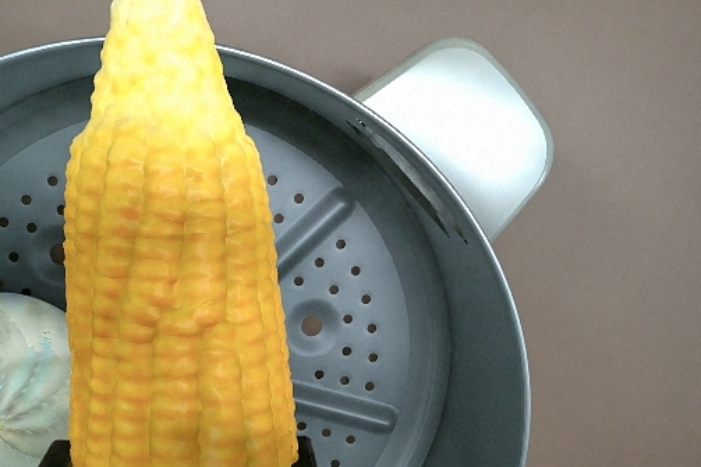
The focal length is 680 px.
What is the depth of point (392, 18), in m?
0.269
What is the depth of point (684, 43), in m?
0.276
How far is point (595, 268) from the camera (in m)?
0.295
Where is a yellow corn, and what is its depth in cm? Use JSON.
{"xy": [188, 173], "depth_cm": 11.9}
